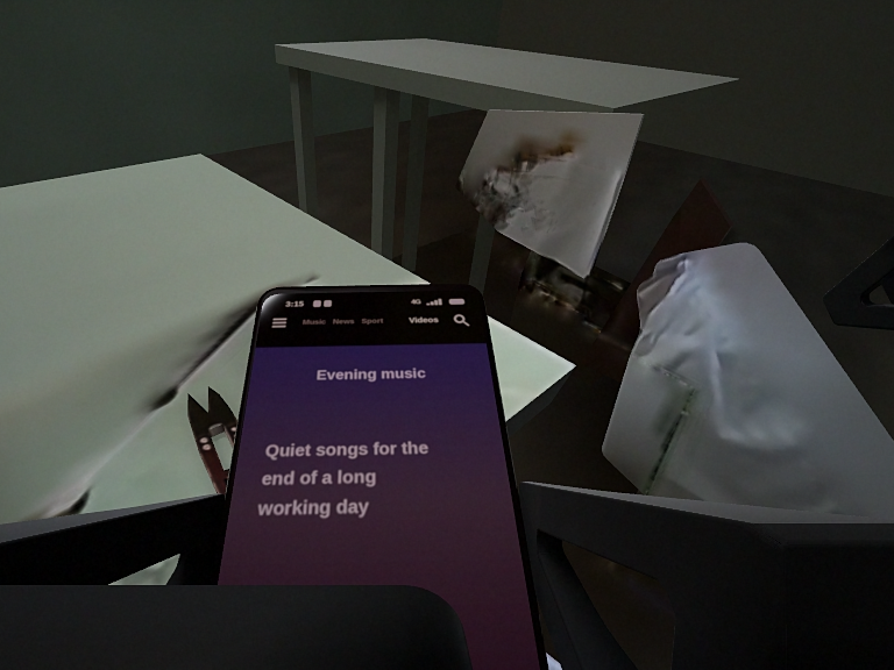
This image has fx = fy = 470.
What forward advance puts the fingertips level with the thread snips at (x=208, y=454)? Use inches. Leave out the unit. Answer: 4.1
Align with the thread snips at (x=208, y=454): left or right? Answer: left
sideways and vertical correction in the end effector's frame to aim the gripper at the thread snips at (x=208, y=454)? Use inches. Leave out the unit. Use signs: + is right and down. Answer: -3.2, 1.0
